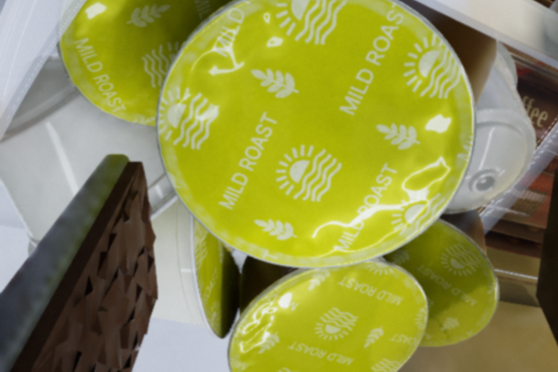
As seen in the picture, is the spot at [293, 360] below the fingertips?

Yes

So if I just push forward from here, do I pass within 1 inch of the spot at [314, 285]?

No

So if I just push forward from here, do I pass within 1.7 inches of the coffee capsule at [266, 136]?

Yes

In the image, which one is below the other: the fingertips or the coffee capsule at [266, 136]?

The fingertips

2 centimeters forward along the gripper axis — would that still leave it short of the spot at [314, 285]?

Yes

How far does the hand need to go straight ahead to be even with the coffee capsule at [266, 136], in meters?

0.007

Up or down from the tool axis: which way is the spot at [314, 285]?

down

